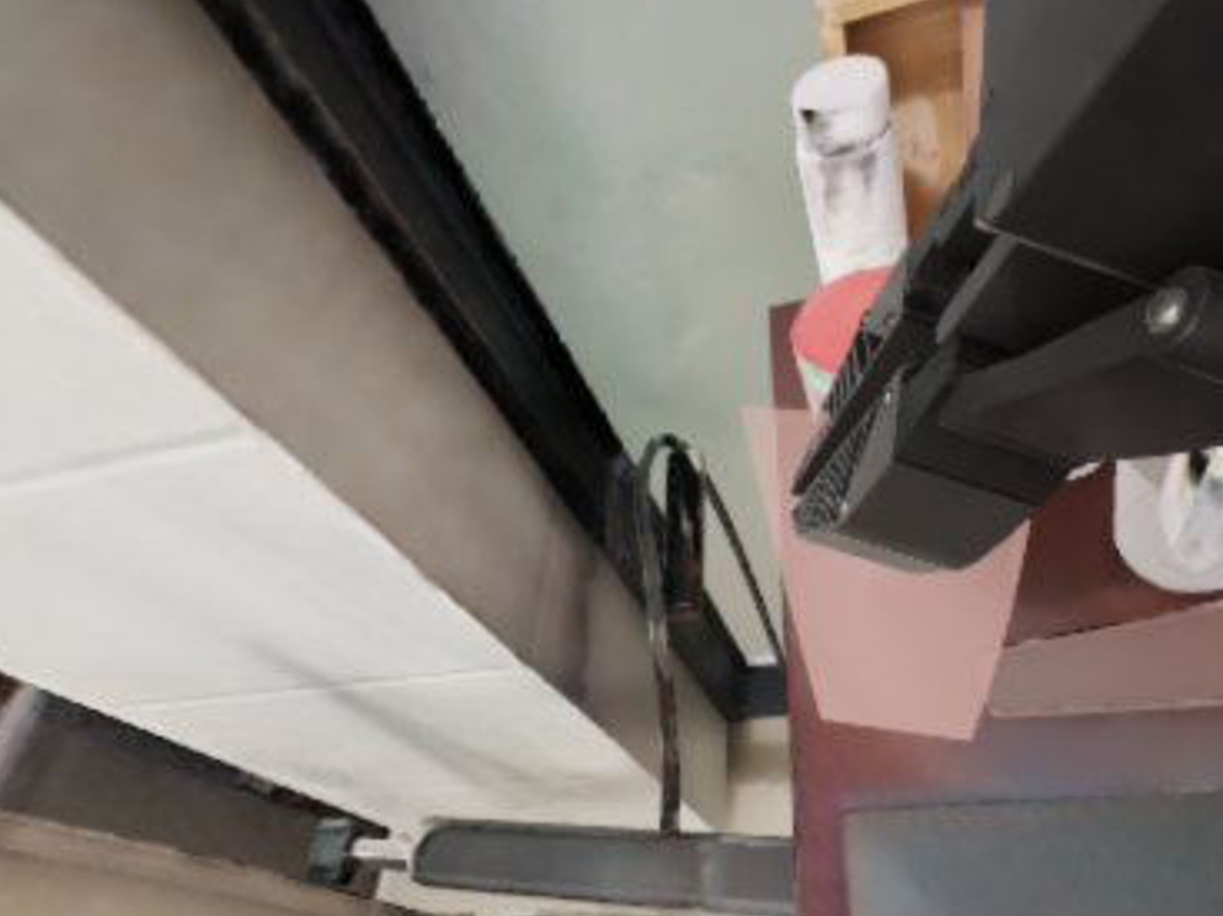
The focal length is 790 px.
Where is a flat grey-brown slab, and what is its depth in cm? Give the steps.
Location: (1211, 641)
Edge pixels: (1131, 620), (1139, 708)
Size in pixels = √((1139 − 1131)² + (708 − 620)²) = 88 px
Actual size ≈ 4.0 cm
Distance from the camera = focal length × actual size / size in pixels = 790 × 4.0 / 88 = 35.9 cm
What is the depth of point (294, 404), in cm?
42.1
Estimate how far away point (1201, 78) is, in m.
0.064
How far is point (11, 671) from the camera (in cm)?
68.2
